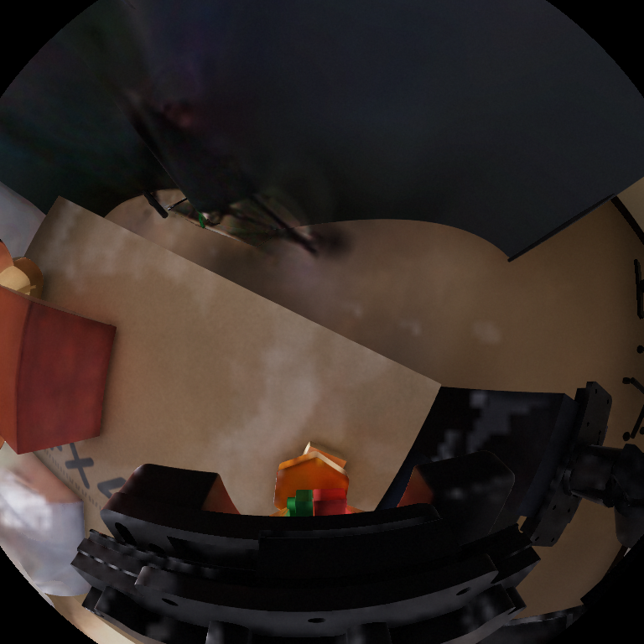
I want to know how far the point at (417, 599) is from the point at (43, 379).
Options: 43.2 cm | 22.3 cm
22.3 cm
How far off is the point at (590, 398) from the point at (95, 421)?
Options: 50.5 cm | 83.4 cm | 137.8 cm | 227.6 cm
50.5 cm
how far away is the point at (441, 425) from the camera in this shot
Options: 43.6 cm | 94.5 cm | 20.1 cm
43.6 cm
Is the point at (417, 599) nearer to the camera than the point at (519, 476), or the other way round?
Options: the point at (519, 476) | the point at (417, 599)
the point at (417, 599)
Would the point at (590, 398) be more than 8 cm from the camera in this shot?
Options: Yes | No
Yes
Can you tell how far the point at (95, 421) is from the camera?
Options: 16.9 cm | 36.8 cm
16.9 cm
